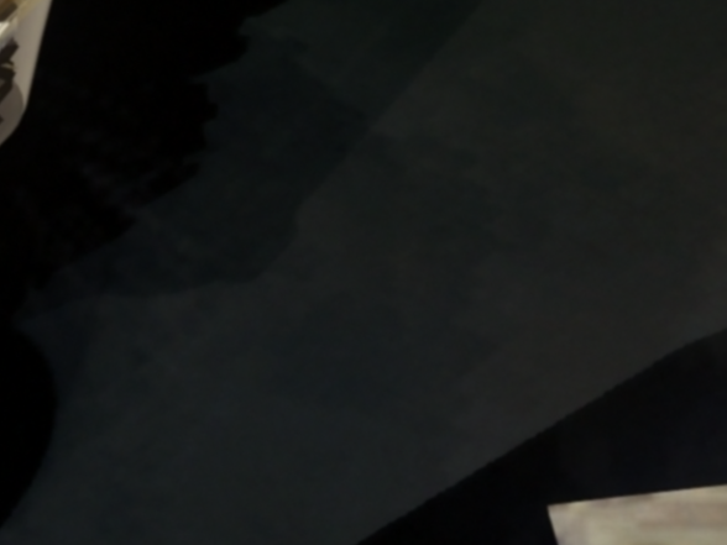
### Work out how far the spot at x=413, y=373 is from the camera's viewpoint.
66.6 centimetres

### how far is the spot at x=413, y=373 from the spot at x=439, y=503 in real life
3.6 centimetres

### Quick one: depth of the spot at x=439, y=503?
64.1 centimetres

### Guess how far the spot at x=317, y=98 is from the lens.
72.7 centimetres

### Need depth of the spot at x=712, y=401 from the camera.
66.0 centimetres

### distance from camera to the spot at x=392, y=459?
64.9 centimetres

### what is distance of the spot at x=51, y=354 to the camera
67.0 centimetres

